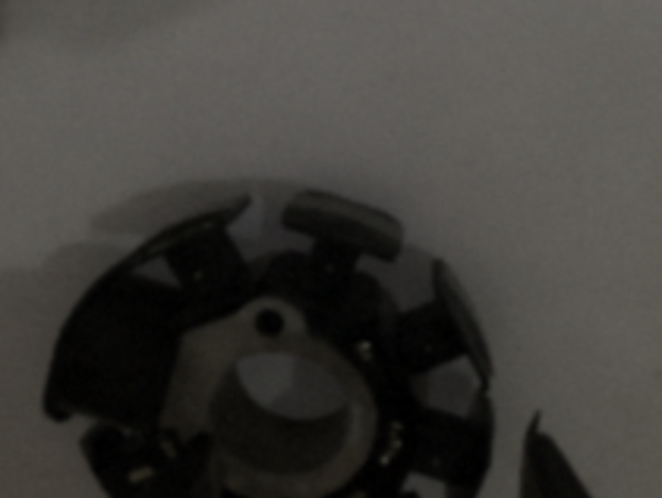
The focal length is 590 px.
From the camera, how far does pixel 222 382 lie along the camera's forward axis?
0.136m

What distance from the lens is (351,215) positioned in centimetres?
11.1

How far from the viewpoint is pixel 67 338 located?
12.0 cm

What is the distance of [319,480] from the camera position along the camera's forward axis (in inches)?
5.04

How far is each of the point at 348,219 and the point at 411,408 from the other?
0.133 ft

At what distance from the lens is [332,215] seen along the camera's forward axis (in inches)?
4.35

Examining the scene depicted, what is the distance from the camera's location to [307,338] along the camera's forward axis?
117 mm

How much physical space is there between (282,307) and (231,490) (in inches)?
1.63

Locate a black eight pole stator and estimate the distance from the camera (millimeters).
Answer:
(319, 307), 112 millimeters

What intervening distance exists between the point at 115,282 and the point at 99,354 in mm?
14

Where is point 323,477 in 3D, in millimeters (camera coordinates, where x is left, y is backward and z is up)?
(-1, -128, -43)

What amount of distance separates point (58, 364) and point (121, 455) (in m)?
0.028

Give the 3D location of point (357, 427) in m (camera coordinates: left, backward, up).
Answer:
(-0.007, -0.122, -0.033)

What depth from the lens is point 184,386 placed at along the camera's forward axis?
0.409 feet

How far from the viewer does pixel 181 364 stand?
12.3cm
